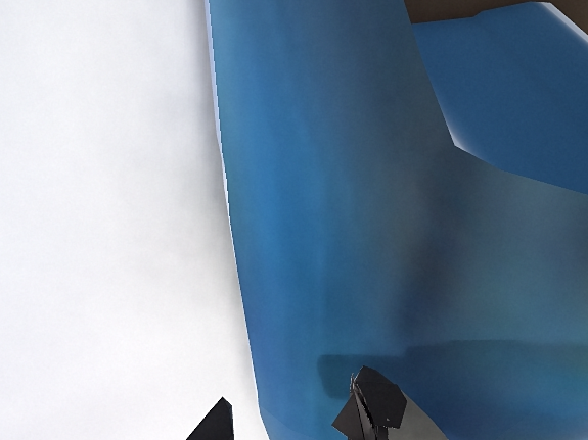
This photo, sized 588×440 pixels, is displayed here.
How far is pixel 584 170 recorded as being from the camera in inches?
4.20

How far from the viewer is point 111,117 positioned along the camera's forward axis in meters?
0.131

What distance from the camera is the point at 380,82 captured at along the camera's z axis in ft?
0.327

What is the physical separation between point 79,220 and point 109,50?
5.6 cm

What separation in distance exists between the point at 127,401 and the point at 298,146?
5.97 inches

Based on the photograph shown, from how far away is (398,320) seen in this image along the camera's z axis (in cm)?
13.2

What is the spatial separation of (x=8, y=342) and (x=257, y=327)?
8.9 centimetres

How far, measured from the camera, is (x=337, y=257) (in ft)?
0.416

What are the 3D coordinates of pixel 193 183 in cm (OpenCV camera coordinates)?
(-3.4, -1.3, 15.1)

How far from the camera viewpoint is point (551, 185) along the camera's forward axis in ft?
0.338

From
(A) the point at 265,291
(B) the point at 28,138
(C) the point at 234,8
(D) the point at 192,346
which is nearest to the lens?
(C) the point at 234,8

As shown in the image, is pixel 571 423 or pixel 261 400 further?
pixel 261 400

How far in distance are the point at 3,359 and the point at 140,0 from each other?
137mm

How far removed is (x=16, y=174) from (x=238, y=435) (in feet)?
0.583

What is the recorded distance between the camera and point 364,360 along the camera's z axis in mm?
148

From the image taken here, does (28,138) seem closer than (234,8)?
No

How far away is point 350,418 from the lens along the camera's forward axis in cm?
11.7

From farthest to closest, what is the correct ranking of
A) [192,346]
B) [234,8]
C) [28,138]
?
[192,346] → [28,138] → [234,8]

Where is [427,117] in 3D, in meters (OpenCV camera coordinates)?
(0.031, -0.024, 0.103)

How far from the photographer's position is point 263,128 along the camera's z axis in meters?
0.115

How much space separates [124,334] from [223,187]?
0.074m

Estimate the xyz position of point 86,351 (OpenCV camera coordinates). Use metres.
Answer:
(-0.081, 0.052, 0.176)
